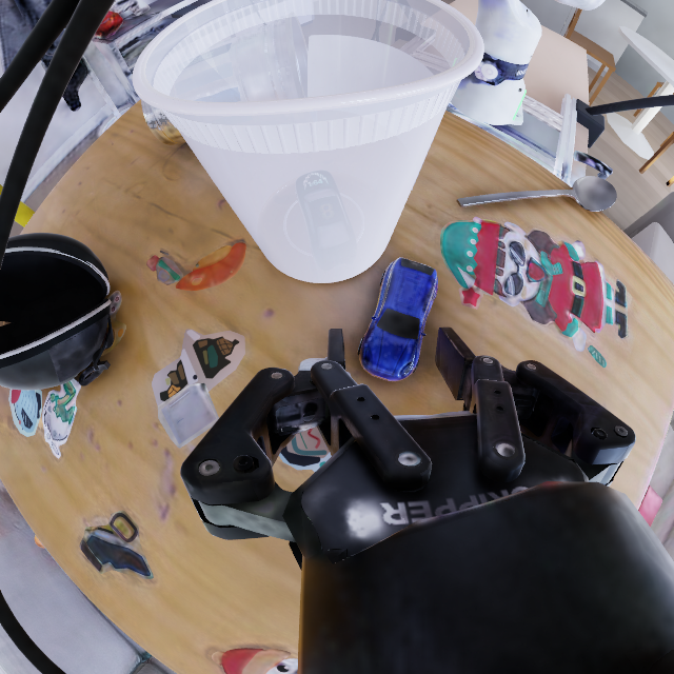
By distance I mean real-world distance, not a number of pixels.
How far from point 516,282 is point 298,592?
0.237 m

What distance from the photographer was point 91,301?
193 mm

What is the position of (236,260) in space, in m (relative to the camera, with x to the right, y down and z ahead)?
(-0.064, -0.049, 0.200)

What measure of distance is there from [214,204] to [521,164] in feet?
0.809

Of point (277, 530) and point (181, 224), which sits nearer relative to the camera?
point (277, 530)

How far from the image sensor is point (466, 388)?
133 millimetres

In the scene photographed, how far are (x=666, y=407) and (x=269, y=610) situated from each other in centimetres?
33.0

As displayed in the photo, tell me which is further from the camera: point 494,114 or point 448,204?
point 494,114

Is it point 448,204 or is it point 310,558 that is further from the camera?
point 448,204

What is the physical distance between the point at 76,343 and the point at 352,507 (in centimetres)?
18.8

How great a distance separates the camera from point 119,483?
0.167m

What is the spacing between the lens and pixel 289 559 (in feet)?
0.517

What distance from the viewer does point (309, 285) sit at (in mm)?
195

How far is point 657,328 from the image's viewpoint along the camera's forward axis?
18.4cm

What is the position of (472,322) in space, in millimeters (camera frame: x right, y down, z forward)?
(82, -9, 188)

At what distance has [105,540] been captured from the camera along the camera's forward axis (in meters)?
0.157

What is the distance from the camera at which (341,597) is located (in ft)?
0.122
